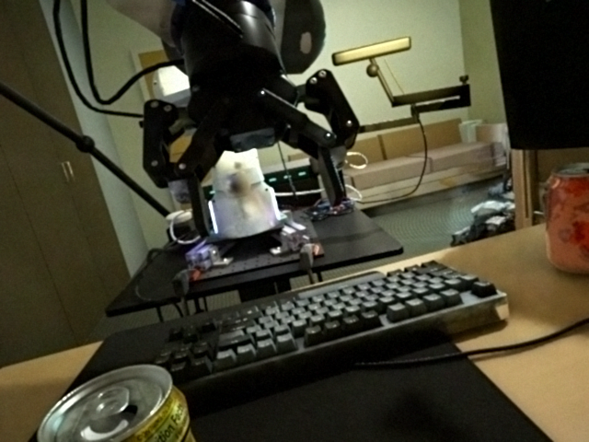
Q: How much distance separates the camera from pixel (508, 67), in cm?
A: 59.6 centimetres
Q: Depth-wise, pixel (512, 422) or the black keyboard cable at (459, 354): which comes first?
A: Pixel (512, 422)
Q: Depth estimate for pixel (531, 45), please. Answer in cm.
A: 54.7 centimetres
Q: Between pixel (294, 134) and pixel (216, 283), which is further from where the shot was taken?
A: Pixel (216, 283)
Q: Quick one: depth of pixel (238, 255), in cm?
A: 84.5 centimetres
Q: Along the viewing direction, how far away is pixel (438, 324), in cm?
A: 35.4 centimetres
